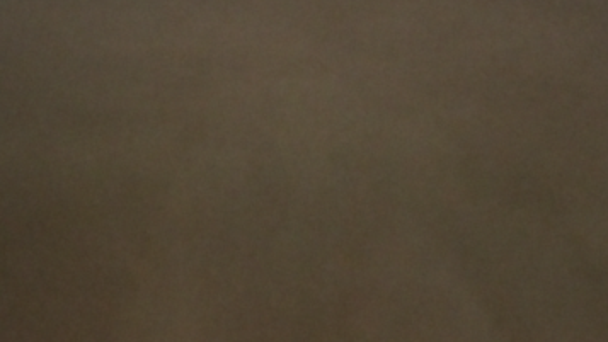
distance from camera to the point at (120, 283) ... 0.040 meters
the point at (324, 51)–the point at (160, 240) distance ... 0.026 meters
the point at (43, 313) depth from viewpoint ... 0.039 meters
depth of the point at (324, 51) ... 0.063 meters
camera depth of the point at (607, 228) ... 0.049 meters
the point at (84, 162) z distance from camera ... 0.049 meters
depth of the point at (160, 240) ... 0.043 meters
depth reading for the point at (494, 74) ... 0.062 meters
